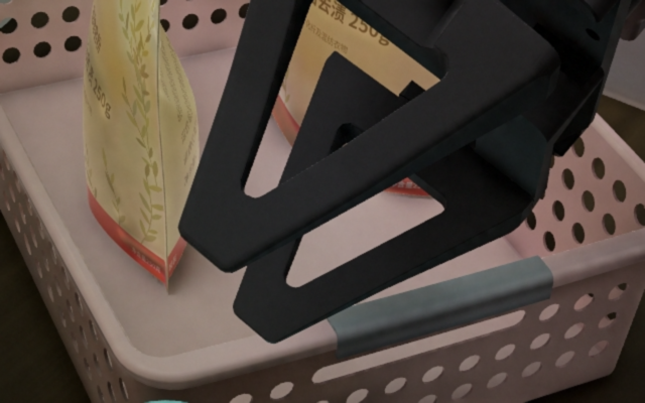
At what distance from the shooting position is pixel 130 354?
0.442 m

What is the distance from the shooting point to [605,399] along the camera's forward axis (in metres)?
0.559

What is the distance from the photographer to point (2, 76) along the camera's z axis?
682 millimetres

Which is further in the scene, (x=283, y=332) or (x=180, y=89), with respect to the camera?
(x=180, y=89)

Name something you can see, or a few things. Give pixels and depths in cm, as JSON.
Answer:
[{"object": "yellow pouch", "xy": [162, 133], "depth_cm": 53.9}]

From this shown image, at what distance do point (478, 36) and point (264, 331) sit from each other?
0.121 m

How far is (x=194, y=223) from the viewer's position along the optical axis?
0.298 m

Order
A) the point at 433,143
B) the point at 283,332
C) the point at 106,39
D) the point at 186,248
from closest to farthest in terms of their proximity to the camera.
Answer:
1. the point at 433,143
2. the point at 283,332
3. the point at 106,39
4. the point at 186,248

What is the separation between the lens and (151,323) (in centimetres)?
57.1

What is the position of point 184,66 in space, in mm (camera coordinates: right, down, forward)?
(-67, -66, 714)

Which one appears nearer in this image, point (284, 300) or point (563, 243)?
point (284, 300)

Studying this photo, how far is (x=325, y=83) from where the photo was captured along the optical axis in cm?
39.6

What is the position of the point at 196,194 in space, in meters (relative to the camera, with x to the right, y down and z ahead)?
(-0.026, -0.001, 0.299)

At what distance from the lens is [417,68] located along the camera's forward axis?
0.606 m

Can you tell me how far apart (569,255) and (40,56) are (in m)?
0.329

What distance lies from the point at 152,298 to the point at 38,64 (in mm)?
160

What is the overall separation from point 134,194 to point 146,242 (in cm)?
2.2

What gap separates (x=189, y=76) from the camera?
0.708 m
